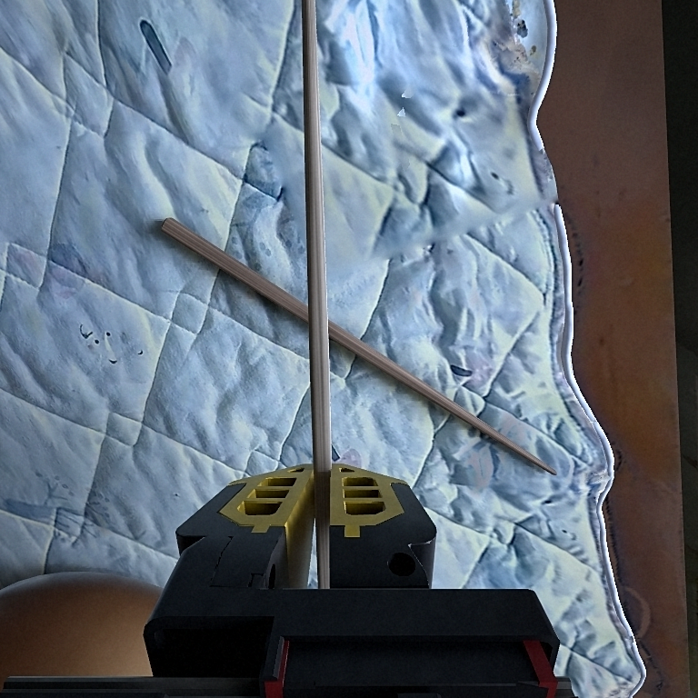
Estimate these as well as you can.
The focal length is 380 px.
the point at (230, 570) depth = 7.3cm
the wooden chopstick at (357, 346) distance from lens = 18.5cm
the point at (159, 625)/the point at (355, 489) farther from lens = The point at (355, 489)
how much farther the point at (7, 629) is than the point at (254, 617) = 12.1cm
